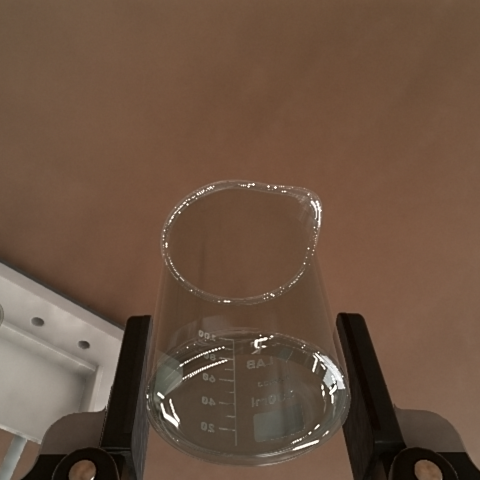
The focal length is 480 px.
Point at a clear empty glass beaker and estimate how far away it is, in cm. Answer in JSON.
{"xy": [229, 385], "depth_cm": 10.5}
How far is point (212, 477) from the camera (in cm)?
35.7
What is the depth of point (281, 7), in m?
0.169
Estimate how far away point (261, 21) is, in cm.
17.2
